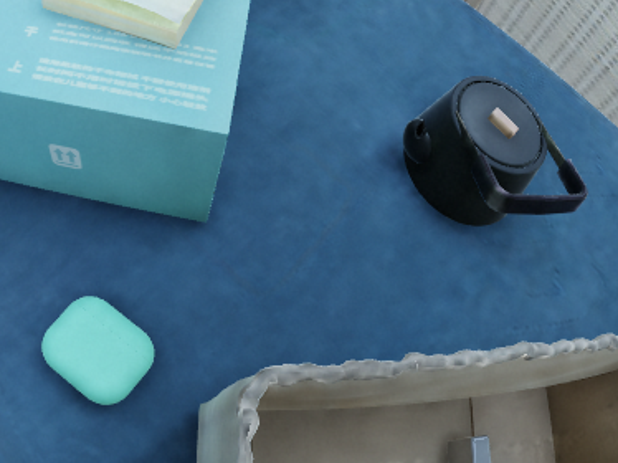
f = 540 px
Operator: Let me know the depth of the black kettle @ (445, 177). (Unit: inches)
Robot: 13.6
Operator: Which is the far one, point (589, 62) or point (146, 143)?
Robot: point (589, 62)
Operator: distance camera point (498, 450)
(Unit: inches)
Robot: 11.9
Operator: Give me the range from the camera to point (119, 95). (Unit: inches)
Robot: 8.9
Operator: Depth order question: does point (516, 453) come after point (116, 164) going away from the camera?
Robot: yes
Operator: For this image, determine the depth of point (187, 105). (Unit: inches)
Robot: 9.2
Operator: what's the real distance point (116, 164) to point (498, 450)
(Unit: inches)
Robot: 10.9
